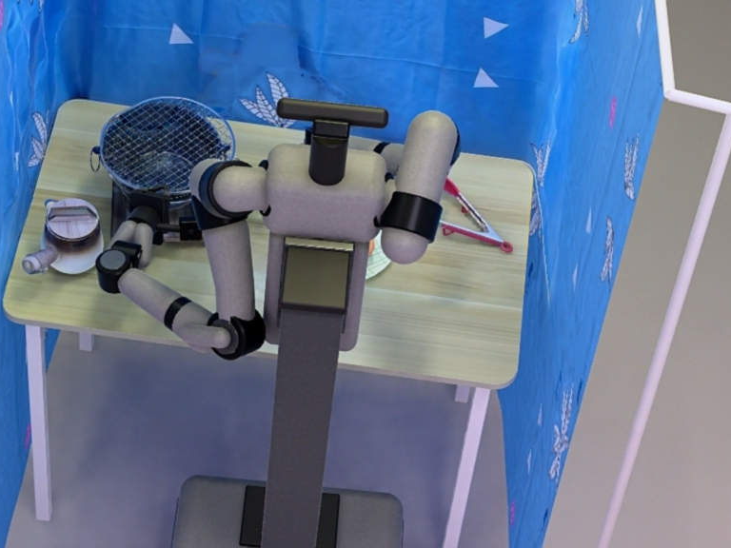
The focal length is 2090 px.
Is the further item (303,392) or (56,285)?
(56,285)

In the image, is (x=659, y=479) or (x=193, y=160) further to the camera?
(x=659, y=479)

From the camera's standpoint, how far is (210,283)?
13.334 feet

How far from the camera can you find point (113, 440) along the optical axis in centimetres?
471.1

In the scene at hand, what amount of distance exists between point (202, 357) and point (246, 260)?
1.34 m

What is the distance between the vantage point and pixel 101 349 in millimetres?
4877

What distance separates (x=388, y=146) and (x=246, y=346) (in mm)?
489

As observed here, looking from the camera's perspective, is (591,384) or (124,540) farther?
(591,384)

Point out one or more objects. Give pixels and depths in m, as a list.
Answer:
- teapot lid (72, 223): 3.981 m

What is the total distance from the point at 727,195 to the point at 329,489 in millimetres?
1536

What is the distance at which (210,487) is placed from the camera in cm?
439.9

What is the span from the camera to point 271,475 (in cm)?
376.8

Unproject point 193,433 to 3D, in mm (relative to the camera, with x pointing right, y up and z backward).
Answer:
(-389, -361, -4742)

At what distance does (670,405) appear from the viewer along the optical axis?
4.91 m

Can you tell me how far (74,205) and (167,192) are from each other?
0.688 feet

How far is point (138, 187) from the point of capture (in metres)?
3.97

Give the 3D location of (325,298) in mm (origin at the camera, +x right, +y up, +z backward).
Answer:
(-64, -40, -3415)

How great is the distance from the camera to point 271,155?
3.46 m
